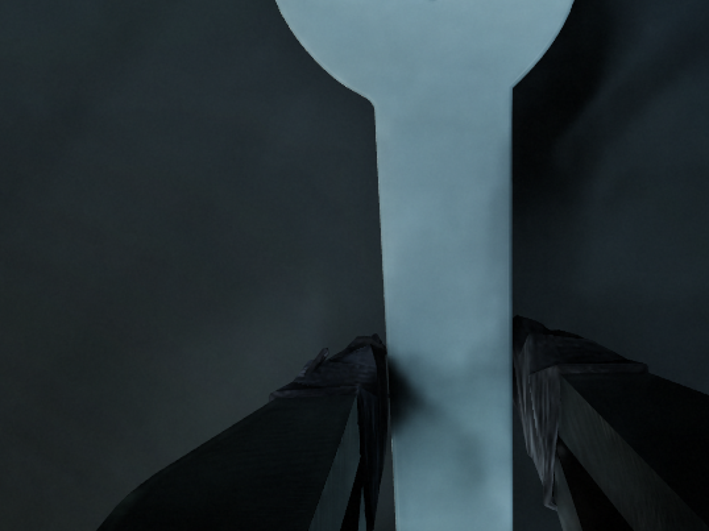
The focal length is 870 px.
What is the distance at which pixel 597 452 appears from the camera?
0.337 ft

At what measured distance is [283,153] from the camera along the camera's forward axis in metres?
0.173

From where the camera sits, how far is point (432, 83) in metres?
0.124

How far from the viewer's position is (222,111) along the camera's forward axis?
17.0cm

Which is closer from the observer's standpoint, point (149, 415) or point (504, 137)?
point (504, 137)

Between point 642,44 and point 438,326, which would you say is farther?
point 642,44

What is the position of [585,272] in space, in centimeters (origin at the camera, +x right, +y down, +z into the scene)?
(4.8, 0.1, 18.1)

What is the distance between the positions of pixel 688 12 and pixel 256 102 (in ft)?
0.277

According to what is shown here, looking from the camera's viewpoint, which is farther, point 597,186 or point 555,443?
point 597,186

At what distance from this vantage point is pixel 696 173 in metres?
0.174

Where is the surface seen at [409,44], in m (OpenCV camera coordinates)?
(0.008, -0.031, 0.122)

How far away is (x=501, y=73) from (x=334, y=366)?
0.048 metres

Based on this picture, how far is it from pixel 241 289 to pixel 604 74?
8.5 centimetres

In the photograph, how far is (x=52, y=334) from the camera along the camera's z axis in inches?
7.37

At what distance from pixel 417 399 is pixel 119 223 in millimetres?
76

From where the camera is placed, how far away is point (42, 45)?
0.167 meters

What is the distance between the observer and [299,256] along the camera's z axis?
0.181 m
